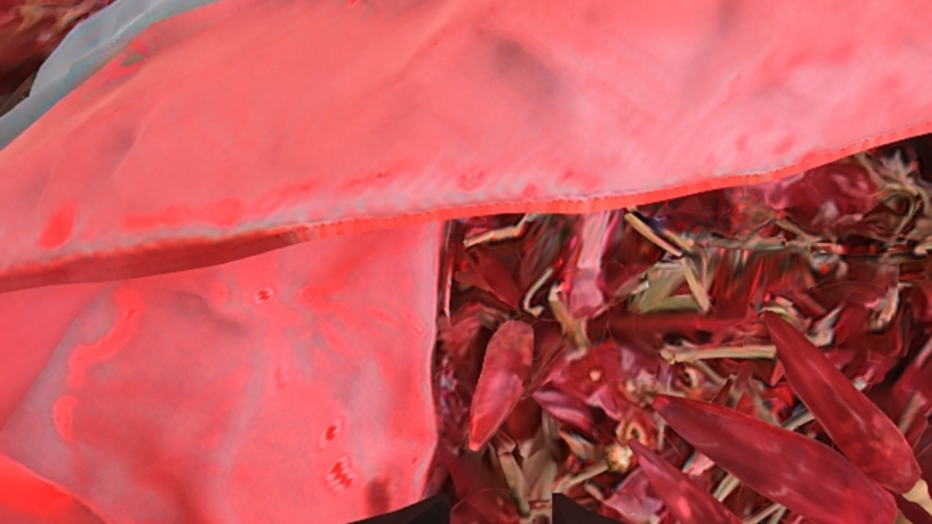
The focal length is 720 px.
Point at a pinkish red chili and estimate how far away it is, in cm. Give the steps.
Pixel: (486, 420)
Edge pixels: (484, 446), (519, 320)
Apparent span = √((519 − 484)² + (446 − 320)²) = 131 px
Actual span ≈ 4.9 cm
Distance from the camera = focal length × actual span / apparent span = 720 × 4.9 / 131 = 26.9 cm
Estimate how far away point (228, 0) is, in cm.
23.6
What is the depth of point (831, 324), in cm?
31.5
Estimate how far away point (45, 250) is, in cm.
14.7
